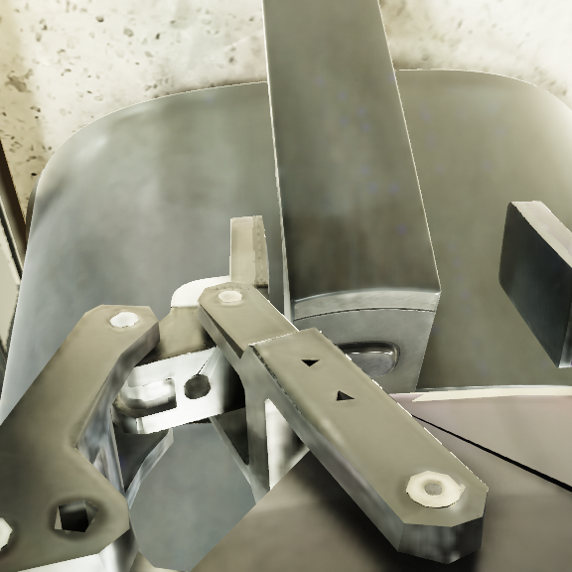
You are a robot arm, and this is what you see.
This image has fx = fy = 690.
Current distance from fingertips to the spot at pixel (347, 8)? Answer in cm. Tell me briefly.
The distance from the fingertips to the spot at pixel (347, 8) is 6.8 cm.
